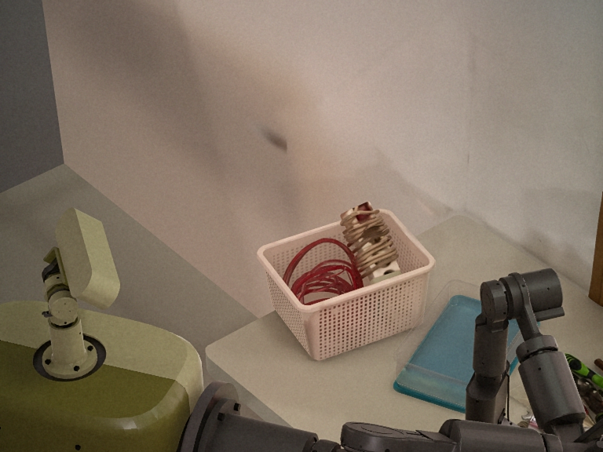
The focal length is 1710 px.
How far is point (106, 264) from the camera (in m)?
2.02
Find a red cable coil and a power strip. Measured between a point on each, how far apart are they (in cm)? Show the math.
Red cable coil: pixel (354, 273), depth ≈ 298.3 cm
Power strip: pixel (360, 220), depth ≈ 297.1 cm
Offset in the image plane ≈ 9.2 cm
Depth offset = 298.3 - 297.1 = 1.2 cm
Straight-line distance = √(offset in the image plane² + depth offset²) = √(9.2² + 1.2²) = 9.3 cm
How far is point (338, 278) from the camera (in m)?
2.99
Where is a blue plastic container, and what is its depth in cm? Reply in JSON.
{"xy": [420, 396], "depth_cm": 281.6}
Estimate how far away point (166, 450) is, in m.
2.08
